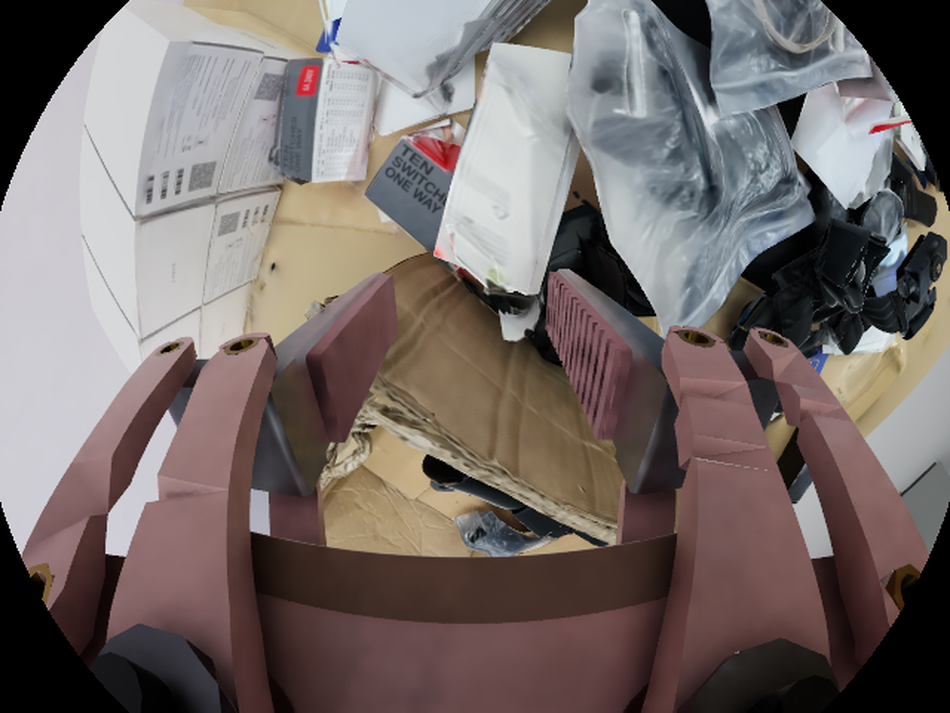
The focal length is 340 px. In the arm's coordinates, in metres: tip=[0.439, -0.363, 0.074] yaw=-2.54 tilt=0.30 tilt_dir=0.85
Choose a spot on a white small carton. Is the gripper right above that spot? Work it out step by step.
White small carton: pixel (508, 238)
Where the gripper would land: (490, 275)
Offset right in the picture ≈ 0.006 m
Offset up in the picture ≈ 0.014 m
Picture right, in the arm's axes = (cos(yaw), sin(yaw)) = (cos(-2.54), sin(-2.54)) = (-0.824, -0.566)
Picture up, in the arm's axes = (-sin(yaw), cos(yaw)) = (0.566, -0.824)
Move = offset right × picture right + offset up × picture up = 0.006 × (-0.824, -0.566) + 0.014 × (0.566, -0.824) = (0.003, -0.015) m
New position = tip + move = (0.439, -0.363) + (0.003, -0.015) = (0.442, -0.378) m
Distance to move = √(0.003² + (-0.015)²) = 0.015 m
Lined up (within 0.02 m)? 0.015 < 0.02, so yes
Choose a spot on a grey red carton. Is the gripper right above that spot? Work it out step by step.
Grey red carton: pixel (312, 115)
Where the gripper would land: (490, 275)
Offset right in the picture ≈ -0.146 m
Offset up in the picture ≈ 0.094 m
Picture right, in the arm's axes = (cos(yaw), sin(yaw)) = (cos(-2.54), sin(-2.54)) = (-0.824, -0.566)
Picture up, in the arm's axes = (-sin(yaw), cos(yaw)) = (0.566, -0.824)
Move = offset right × picture right + offset up × picture up = -0.146 × (-0.824, -0.566) + 0.094 × (0.566, -0.824) = (0.174, 0.005) m
New position = tip + move = (0.439, -0.363) + (0.174, 0.005) = (0.613, -0.358) m
Distance to move = √(0.174² + 0.005²) = 0.174 m
Lined up (within 0.02 m)? 0.174 ≥ 0.02, so no
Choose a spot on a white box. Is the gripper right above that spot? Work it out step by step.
White box: pixel (138, 254)
Where the gripper would land: (490, 275)
Offset right in the picture ≈ -0.259 m
Offset up in the picture ≈ 0.027 m
Picture right, in the arm's axes = (cos(yaw), sin(yaw)) = (cos(-2.54), sin(-2.54)) = (-0.824, -0.566)
Picture up, in the arm's axes = (-sin(yaw), cos(yaw)) = (0.566, -0.824)
Move = offset right × picture right + offset up × picture up = -0.259 × (-0.824, -0.566) + 0.027 × (0.566, -0.824) = (0.229, 0.124) m
New position = tip + move = (0.439, -0.363) + (0.229, 0.124) = (0.668, -0.239) m
Distance to move = √(0.229² + 0.124²) = 0.260 m
Lined up (within 0.02 m)? 0.260 ≥ 0.02, so no
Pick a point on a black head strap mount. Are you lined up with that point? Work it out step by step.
Black head strap mount: pixel (843, 326)
Where the gripper would land: (490, 275)
Offset right in the picture ≈ 0.265 m
Offset up in the picture ≈ -0.023 m
Picture right, in the arm's axes = (cos(yaw), sin(yaw)) = (cos(-2.54), sin(-2.54)) = (-0.824, -0.566)
Picture up, in the arm's axes = (-sin(yaw), cos(yaw)) = (0.566, -0.824)
Move = offset right × picture right + offset up × picture up = 0.265 × (-0.824, -0.566) + (-0.023) × (0.566, -0.824) = (-0.231, -0.131) m
New position = tip + move = (0.439, -0.363) + (-0.231, -0.131) = (0.208, -0.494) m
Distance to move = √((-0.231)² + (-0.131)²) = 0.266 m
Lined up (within 0.02 m)? 0.266 ≥ 0.02, so no
